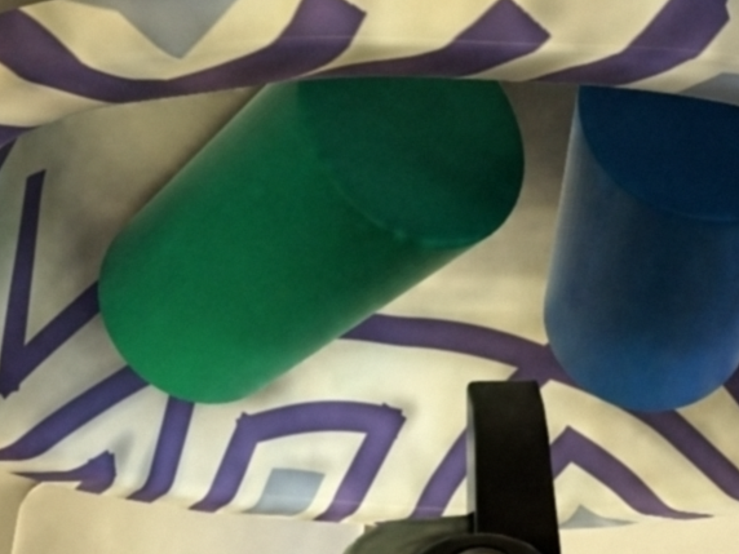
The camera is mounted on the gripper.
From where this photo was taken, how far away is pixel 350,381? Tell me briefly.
The photo places pixel 350,381 at a depth of 24.6 centimeters.
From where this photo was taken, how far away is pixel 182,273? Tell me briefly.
The photo places pixel 182,273 at a depth of 19.3 centimeters.
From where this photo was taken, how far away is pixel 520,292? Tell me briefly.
The photo places pixel 520,292 at a depth of 24.4 centimeters.
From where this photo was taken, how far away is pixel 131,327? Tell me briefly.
The photo places pixel 131,327 at a depth of 20.7 centimeters.
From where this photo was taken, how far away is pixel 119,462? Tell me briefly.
The photo places pixel 119,462 at a depth of 22.8 centimeters.
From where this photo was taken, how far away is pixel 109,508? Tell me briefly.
The photo places pixel 109,508 at a depth of 33.2 centimeters.
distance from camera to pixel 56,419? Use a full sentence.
Seen from the camera, pixel 56,419 lies at a depth of 22.0 centimeters.
